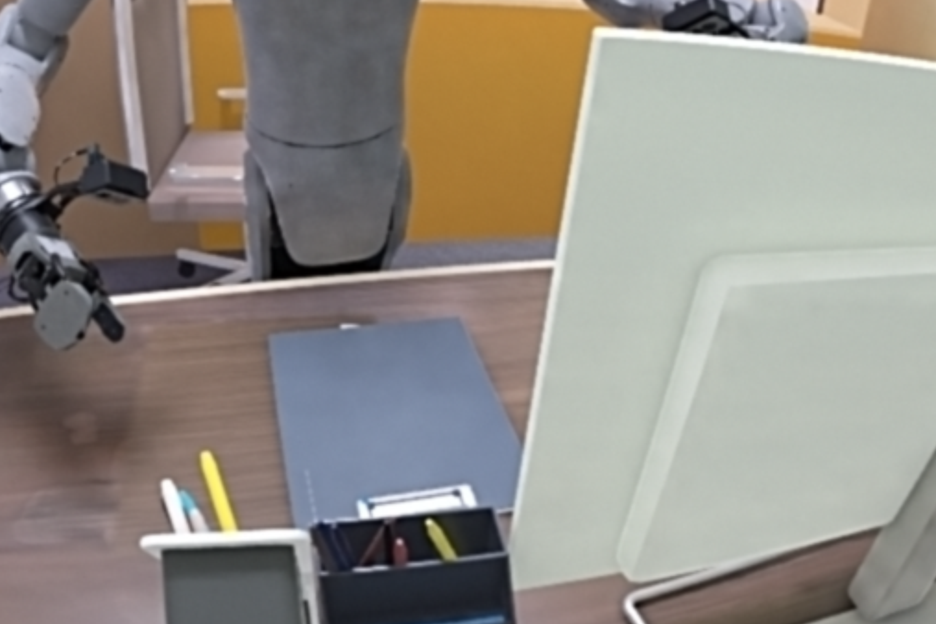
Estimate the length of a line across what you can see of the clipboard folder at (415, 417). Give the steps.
Real size ≈ 23.8 cm
Endpoints: (280, 435), (501, 406)
Size in pixels = √((501 - 280)² + (435 - 406)²) = 223 px
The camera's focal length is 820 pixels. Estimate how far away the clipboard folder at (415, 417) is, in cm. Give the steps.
Distance from the camera = focal length × real size / size in pixels = 820 × 23.8 / 223 = 87.5 cm
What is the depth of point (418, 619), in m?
0.521
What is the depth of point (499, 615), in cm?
53.4
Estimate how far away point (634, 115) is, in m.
0.374
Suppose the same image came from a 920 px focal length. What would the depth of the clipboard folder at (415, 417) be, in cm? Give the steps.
Distance from the camera = focal length × real size / size in pixels = 920 × 23.8 / 223 = 98.2 cm
